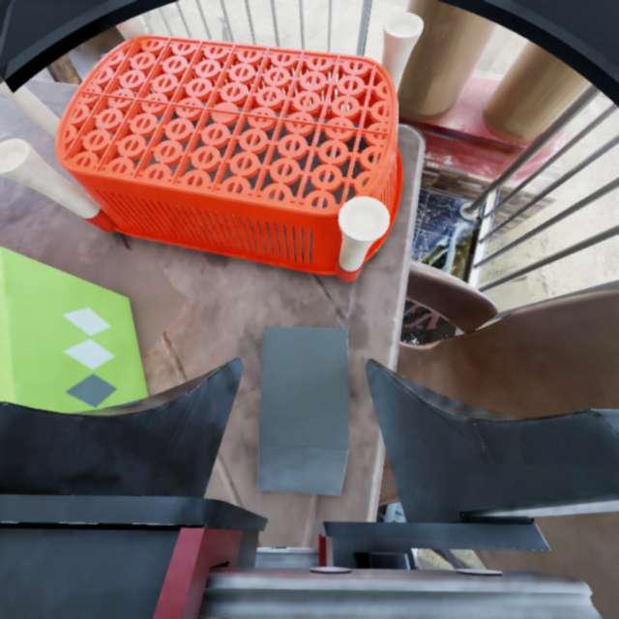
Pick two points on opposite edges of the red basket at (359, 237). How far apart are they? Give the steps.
Physical size: about 29.7 cm
Edges: (66, 105), (399, 150)
Apparent size = sqrt((399 - 66)^2 + (150 - 105)^2) = 336 px
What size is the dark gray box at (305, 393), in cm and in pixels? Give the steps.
Physical size: about 13.1 cm
Edges: (301, 493), (308, 328)
Apparent size = sqrt((308 - 301)^2 + (493 - 328)^2) = 165 px
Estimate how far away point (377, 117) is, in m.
0.173
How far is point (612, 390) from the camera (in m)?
0.223
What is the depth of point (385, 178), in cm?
16.7
